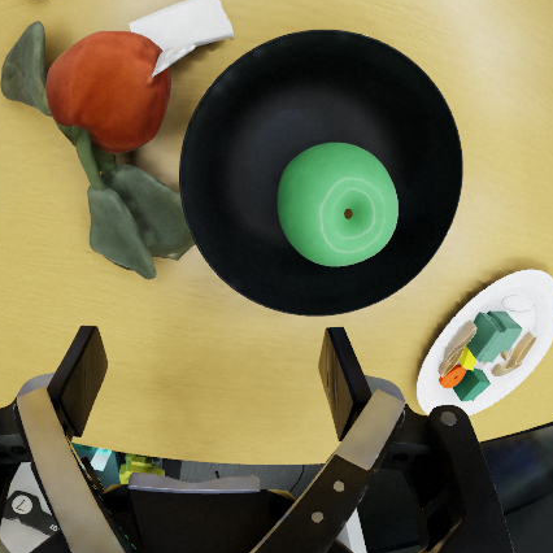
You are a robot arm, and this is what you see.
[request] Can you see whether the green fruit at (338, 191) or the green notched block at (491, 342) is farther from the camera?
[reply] The green notched block
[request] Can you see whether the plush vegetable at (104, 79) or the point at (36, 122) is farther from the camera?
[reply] The point at (36, 122)
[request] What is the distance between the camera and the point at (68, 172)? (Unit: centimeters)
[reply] Approx. 21.5 centimeters
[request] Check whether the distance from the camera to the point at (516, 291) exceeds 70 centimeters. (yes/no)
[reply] No
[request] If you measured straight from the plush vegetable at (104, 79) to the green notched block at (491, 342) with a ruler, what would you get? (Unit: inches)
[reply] Approx. 15.5 inches
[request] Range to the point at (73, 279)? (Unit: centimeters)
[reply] Approx. 25.9 centimeters
